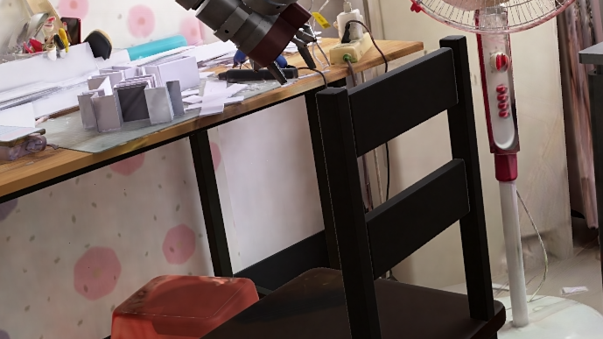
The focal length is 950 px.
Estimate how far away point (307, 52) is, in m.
1.578
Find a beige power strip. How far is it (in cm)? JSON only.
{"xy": [341, 48], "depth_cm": 183.0}
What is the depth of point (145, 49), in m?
2.150
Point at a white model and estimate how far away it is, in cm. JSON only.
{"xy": [123, 91], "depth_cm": 159.7}
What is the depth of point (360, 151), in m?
1.135
